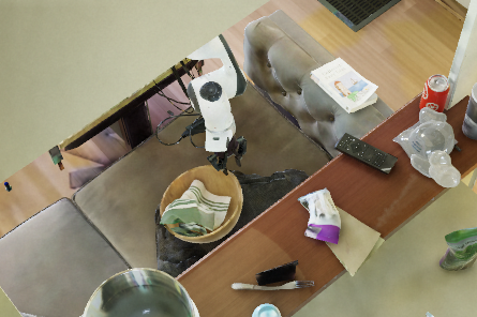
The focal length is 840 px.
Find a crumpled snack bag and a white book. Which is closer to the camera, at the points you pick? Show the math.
Crumpled snack bag: pixel (324, 230), depth ≈ 214.8 cm
White book: pixel (346, 92), depth ≈ 276.2 cm
Comparison: 214.8 < 276.2
Closer to the camera: crumpled snack bag
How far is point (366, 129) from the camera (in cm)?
275.2
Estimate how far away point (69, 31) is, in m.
0.956
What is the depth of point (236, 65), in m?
2.488
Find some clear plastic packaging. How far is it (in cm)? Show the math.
Pixel: (433, 146)
Edges: (417, 170), (453, 132)
Apparent size = √((453 - 417)² + (170 - 132)²) = 52 px
True size ≈ 13.3 cm
Depth = focal length · true size / apparent size = 840 · 13.3 / 52 = 214.8 cm
